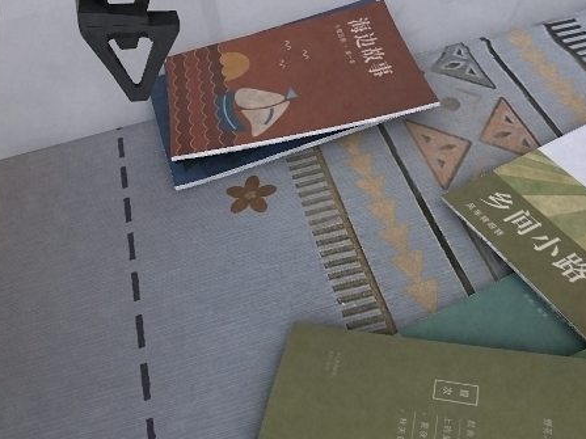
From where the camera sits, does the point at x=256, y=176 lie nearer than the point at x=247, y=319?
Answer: No
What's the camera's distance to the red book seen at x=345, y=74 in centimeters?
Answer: 50.9 centimetres
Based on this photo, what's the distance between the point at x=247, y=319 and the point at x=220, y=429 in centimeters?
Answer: 7.9 centimetres
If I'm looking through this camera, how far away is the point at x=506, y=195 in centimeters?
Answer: 41.3 centimetres
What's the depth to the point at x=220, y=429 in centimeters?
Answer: 33.0 centimetres
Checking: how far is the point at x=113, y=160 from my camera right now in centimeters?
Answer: 50.1 centimetres
